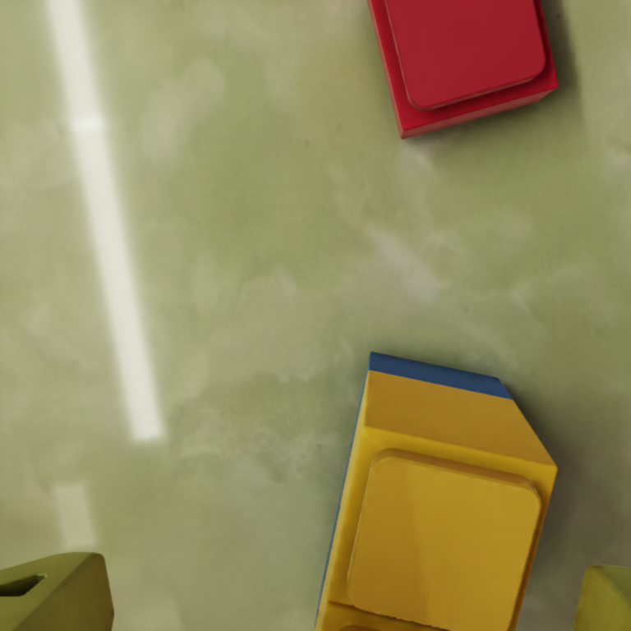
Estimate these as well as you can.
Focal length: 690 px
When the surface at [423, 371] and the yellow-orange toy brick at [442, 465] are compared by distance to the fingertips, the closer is the yellow-orange toy brick at [442, 465].
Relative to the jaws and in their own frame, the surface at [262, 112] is 2 centimetres left, 5 centimetres up and 10 centimetres forward.
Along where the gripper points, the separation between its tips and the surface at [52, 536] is 7 centimetres.
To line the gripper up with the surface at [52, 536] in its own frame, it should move 8 centimetres left and 6 centimetres down.
